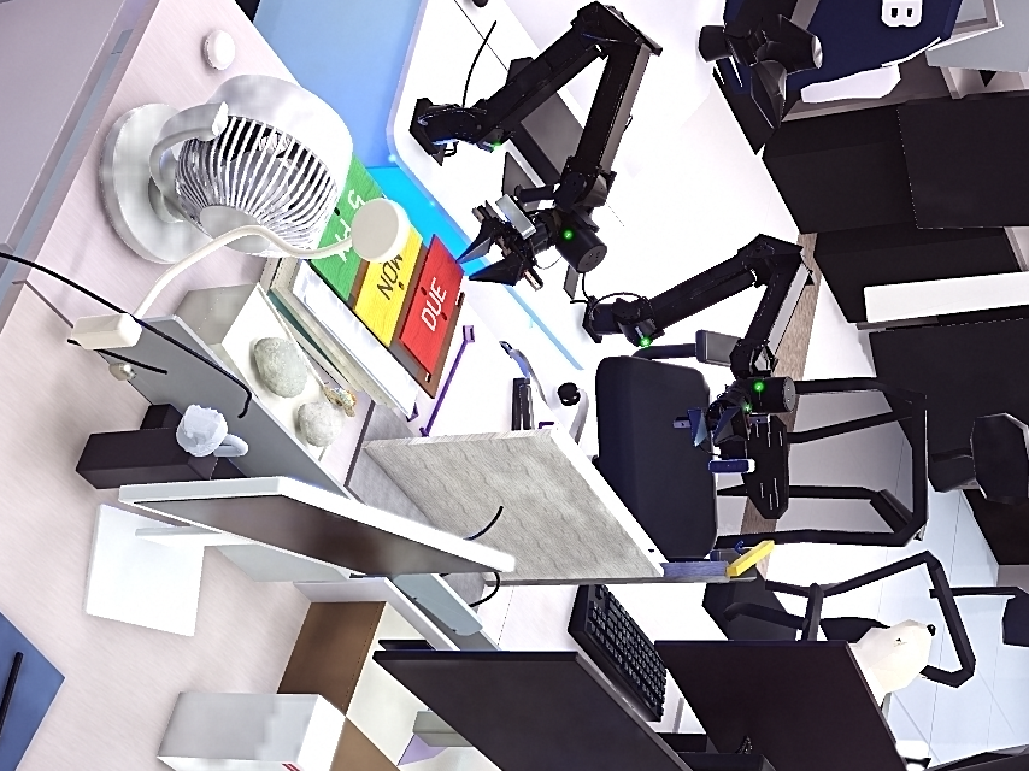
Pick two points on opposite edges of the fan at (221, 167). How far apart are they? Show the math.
Physical size ≈ 31.5 cm
Endpoints: (100, 180), (351, 154)
Apparent size = √((351 − 100)² + (180 − 154)²) = 252 px
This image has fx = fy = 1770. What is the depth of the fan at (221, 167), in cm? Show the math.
Depth = focal length × physical size / apparent size = 1770 × 31.5 / 252 = 221.2 cm
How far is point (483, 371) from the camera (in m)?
2.999
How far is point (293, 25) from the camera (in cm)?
341.9
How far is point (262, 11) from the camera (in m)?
3.492
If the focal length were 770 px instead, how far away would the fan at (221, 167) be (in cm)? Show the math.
Depth = focal length × physical size / apparent size = 770 × 31.5 / 252 = 96.2 cm
